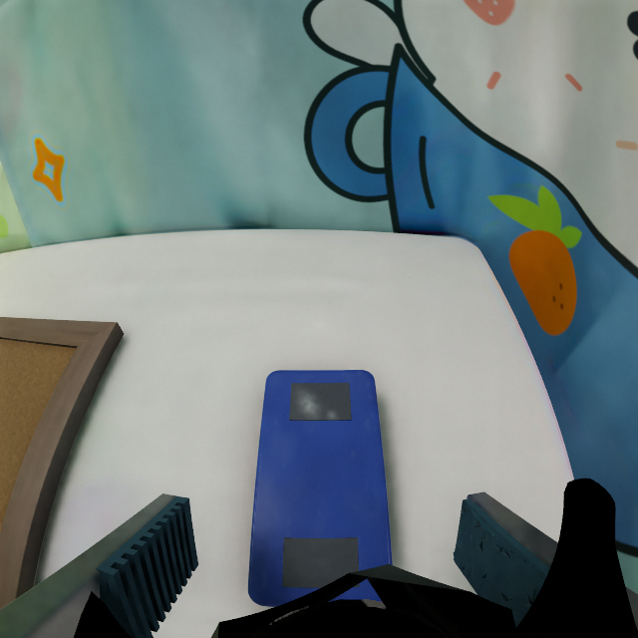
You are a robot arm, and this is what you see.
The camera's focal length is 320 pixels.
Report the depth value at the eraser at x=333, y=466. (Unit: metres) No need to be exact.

Roughly 0.12 m from the viewpoint.

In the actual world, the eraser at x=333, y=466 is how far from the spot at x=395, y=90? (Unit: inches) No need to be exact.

Best guess: 11 in.

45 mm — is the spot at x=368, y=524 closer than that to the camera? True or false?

False.

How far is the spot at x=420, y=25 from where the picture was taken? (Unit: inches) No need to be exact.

It's 7 in away.

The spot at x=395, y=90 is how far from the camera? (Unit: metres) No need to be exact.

Approximately 0.22 m.

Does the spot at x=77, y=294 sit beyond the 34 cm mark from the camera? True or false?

False.

